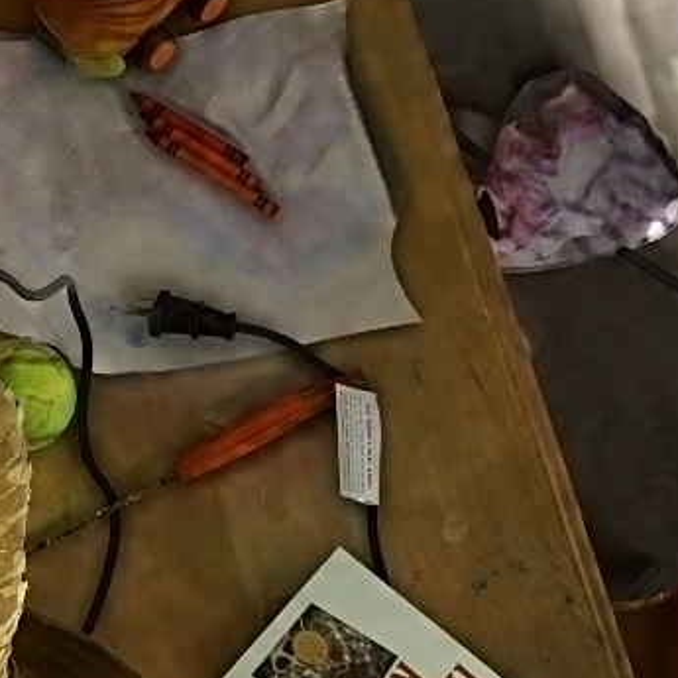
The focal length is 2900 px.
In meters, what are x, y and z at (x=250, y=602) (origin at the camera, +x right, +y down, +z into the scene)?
(-0.048, 0.144, 1.587)

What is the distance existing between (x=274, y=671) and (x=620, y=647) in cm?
19.2

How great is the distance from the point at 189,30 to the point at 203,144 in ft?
0.256

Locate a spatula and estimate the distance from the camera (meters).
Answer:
[230,445], 1.604 meters

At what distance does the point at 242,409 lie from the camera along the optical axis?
63.99 inches

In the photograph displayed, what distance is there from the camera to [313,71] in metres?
1.693

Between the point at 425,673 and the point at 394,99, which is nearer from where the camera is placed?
the point at 425,673

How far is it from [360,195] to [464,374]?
0.402 ft

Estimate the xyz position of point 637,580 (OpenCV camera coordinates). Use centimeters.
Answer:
(23.5, 19.0, 227.5)

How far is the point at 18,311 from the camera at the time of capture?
159.4 centimetres

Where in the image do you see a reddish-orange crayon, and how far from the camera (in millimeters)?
(160, 109), 1677 millimeters

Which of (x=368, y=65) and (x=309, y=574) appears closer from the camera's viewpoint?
(x=309, y=574)

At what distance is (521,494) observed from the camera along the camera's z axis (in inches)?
63.29

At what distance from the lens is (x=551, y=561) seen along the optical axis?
1594 millimetres

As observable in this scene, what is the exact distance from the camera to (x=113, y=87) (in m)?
1.690

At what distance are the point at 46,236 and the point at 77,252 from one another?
2.0 centimetres

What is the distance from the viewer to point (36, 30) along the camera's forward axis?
168.3 centimetres

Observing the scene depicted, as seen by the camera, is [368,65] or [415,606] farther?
[368,65]

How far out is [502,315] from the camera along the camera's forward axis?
1649mm
